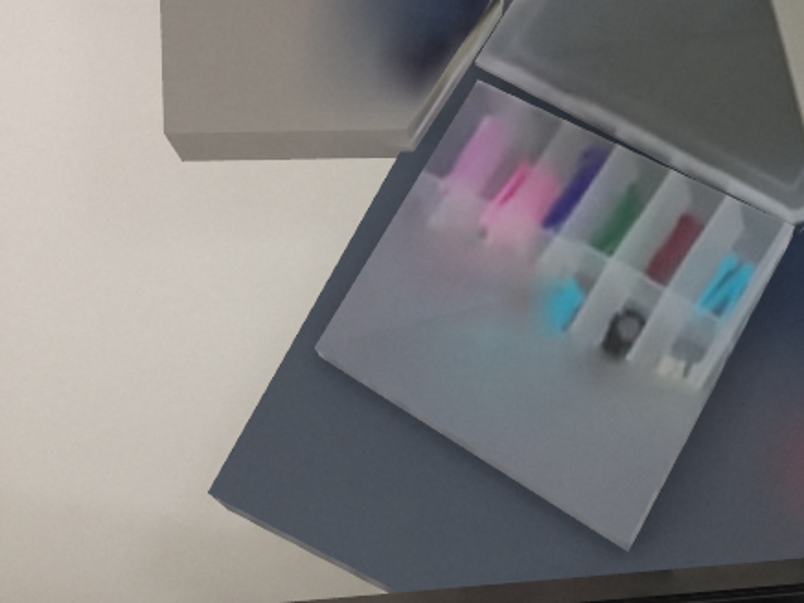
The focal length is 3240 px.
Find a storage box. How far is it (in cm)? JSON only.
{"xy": [560, 252], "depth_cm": 219.5}
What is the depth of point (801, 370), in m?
2.209
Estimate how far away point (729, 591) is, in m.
1.363
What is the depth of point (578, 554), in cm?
218.4
